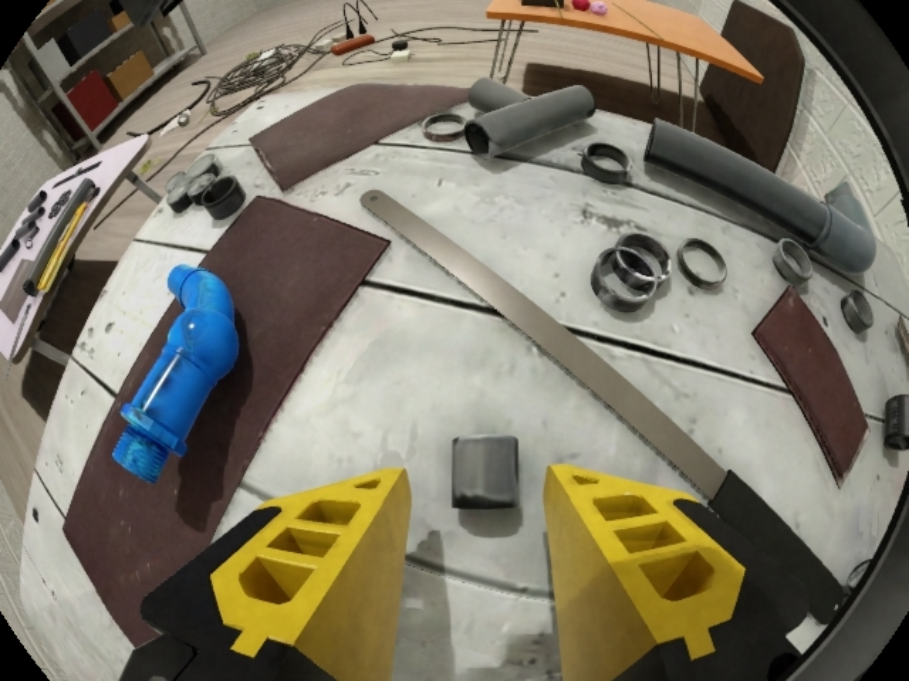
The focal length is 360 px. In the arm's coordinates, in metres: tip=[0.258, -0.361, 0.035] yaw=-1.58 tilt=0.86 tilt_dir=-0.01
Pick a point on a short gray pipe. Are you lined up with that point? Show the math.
Short gray pipe: pixel (486, 483)
Going straight down, the gripper lands at: (477, 484)
Error right in the image: about 0.002 m
Error up in the image: about 0.000 m
Image right, in the arm's axes = (cos(yaw), sin(yaw)) = (cos(-1.58), sin(-1.58)) = (-0.009, -1.000)
Image up, in the arm's axes = (-sin(yaw), cos(yaw)) = (1.000, -0.009)
Move = error right * image right + error up * image up = 0.002 * (-0.009, -1.000) + 0.000 * (1.000, -0.009) = (0.000, -0.002) m
New position = tip + move = (0.258, -0.361) + (0.000, -0.002) = (0.258, -0.363) m
Length of the move = sqrt(0.000^2 + (-0.002)^2) = 0.002 m
Lined up (within 0.02 m)? 0.002 < 0.02, so yes
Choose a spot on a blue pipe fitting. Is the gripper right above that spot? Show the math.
Blue pipe fitting: pixel (193, 359)
Going straight down, the gripper lands at: (477, 484)
Error right in the image: about -0.105 m
Error up in the image: about 0.037 m
Image right, in the arm's axes = (cos(yaw), sin(yaw)) = (cos(-1.58), sin(-1.58)) = (-0.009, -1.000)
Image up, in the arm's axes = (-sin(yaw), cos(yaw)) = (1.000, -0.009)
Move = error right * image right + error up * image up = -0.105 * (-0.009, -1.000) + 0.037 * (1.000, -0.009) = (0.038, 0.105) m
New position = tip + move = (0.258, -0.361) + (0.038, 0.105) = (0.296, -0.256) m
Length of the move = sqrt(0.038^2 + 0.105^2) = 0.112 m
Lined up (within 0.02 m)? 0.112 >= 0.02, so no
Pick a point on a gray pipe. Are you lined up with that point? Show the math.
Gray pipe: pixel (828, 224)
Going straight down, the gripper lands at: (477, 484)
Error right in the image: about 0.219 m
Error up in the image: about 0.111 m
Image right, in the arm's axes = (cos(yaw), sin(yaw)) = (cos(-1.58), sin(-1.58)) = (-0.009, -1.000)
Image up, in the arm's axes = (-sin(yaw), cos(yaw)) = (1.000, -0.009)
Move = error right * image right + error up * image up = 0.219 * (-0.009, -1.000) + 0.111 * (1.000, -0.009) = (0.109, -0.220) m
New position = tip + move = (0.258, -0.361) + (0.109, -0.220) = (0.367, -0.581) m
Length of the move = sqrt(0.109^2 + (-0.220)^2) = 0.246 m
Lined up (within 0.02 m)? 0.246 >= 0.02, so no
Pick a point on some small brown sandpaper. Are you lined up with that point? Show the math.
Small brown sandpaper: pixel (814, 378)
Going straight down, the gripper lands at: (477, 484)
Error right in the image: about 0.170 m
Error up in the image: about 0.027 m
Image right, in the arm's axes = (cos(yaw), sin(yaw)) = (cos(-1.58), sin(-1.58)) = (-0.009, -1.000)
Image up, in the arm's axes = (-sin(yaw), cos(yaw)) = (1.000, -0.009)
Move = error right * image right + error up * image up = 0.170 * (-0.009, -1.000) + 0.027 * (1.000, -0.009) = (0.025, -0.170) m
New position = tip + move = (0.258, -0.361) + (0.025, -0.170) = (0.283, -0.531) m
Length of the move = sqrt(0.025^2 + (-0.170)^2) = 0.172 m
Lined up (within 0.02 m)? 0.172 >= 0.02, so no
